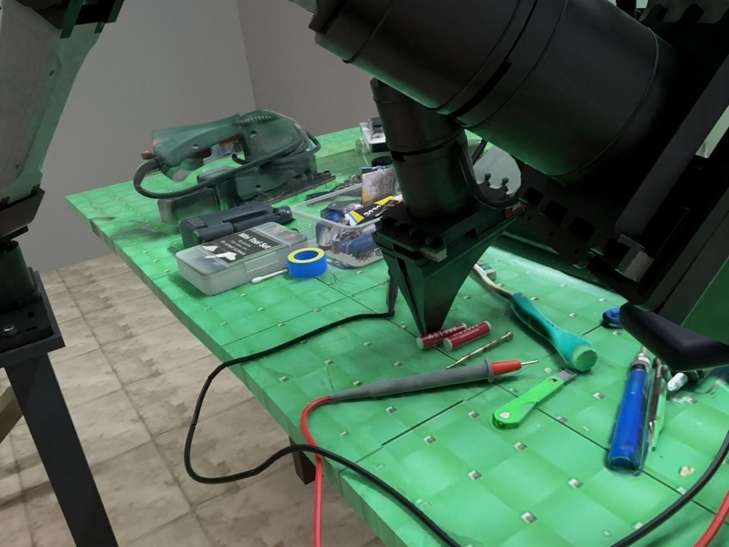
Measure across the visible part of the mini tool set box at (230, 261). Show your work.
Real size ≈ 13.9 cm
Opposite edges: (183, 277), (306, 236)
Apparent size = √((306 - 183)² + (277 - 236)²) = 130 px
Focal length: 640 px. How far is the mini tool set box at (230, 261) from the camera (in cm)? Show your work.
Depth = focal length × real size / apparent size = 640 × 13.9 / 130 = 68.4 cm
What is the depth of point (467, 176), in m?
0.437
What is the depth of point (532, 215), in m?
0.257
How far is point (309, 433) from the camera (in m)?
0.425
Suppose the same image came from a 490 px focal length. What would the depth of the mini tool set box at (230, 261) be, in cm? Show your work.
Depth = focal length × real size / apparent size = 490 × 13.9 / 130 = 52.4 cm
